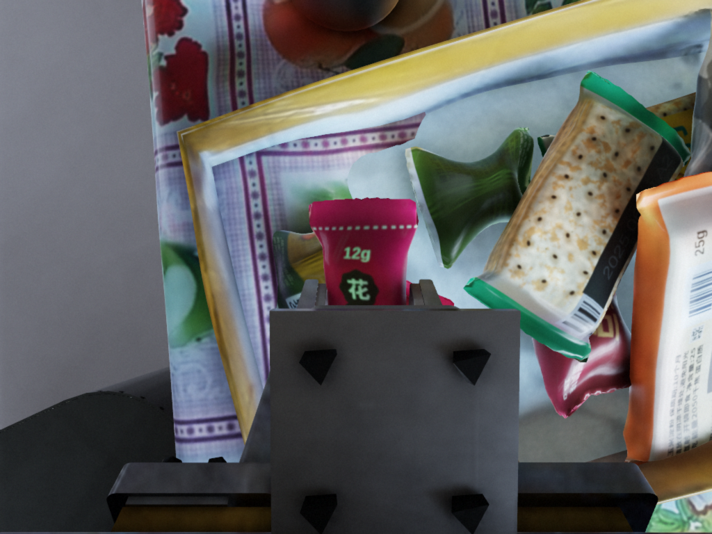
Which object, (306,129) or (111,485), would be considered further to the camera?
(111,485)

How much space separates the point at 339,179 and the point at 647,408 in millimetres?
163

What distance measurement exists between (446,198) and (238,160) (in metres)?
0.10

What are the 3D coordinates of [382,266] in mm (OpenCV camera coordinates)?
(8, 0, 151)

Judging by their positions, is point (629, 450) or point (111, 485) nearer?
point (629, 450)

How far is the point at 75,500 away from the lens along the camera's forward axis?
56.0 cm

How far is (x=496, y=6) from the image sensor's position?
0.24 metres

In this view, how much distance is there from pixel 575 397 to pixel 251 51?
215 millimetres

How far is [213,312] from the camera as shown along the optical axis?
0.601 feet

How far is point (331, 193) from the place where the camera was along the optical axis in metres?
0.23

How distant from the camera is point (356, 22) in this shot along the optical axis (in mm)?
228

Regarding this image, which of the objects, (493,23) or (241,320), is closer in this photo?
(241,320)

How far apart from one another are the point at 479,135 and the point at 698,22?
4.20 inches

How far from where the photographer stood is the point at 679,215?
0.542 ft

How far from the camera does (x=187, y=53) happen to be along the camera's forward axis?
23.5cm

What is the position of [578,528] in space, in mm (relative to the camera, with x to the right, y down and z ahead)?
(33, 39, 73)

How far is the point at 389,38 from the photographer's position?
236 mm
